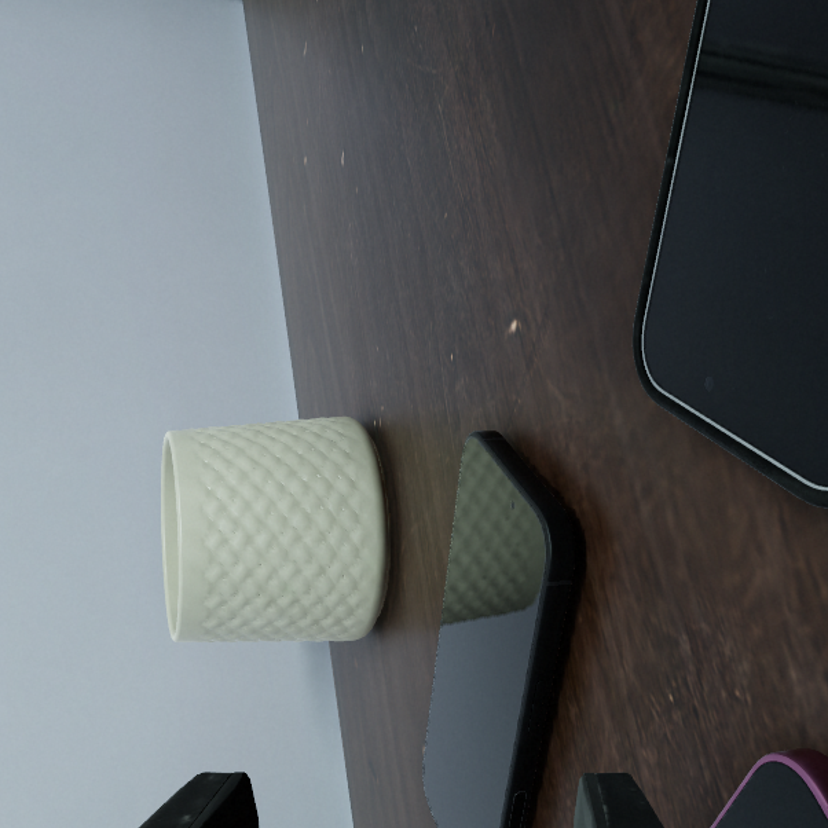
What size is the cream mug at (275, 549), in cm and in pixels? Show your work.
Real size ≈ 9.5 cm
Endpoints: (275, 420), (275, 642)
Apparent size = 642 - 420 = 222 px
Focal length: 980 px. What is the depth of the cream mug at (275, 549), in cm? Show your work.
Depth = focal length × real size / apparent size = 980 × 9.5 / 222 = 41.9 cm
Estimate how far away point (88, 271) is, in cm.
62.7
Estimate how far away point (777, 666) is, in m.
0.185
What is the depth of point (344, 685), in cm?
49.8
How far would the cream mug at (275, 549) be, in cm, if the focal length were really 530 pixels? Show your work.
Depth = focal length × real size / apparent size = 530 × 9.5 / 222 = 22.7 cm
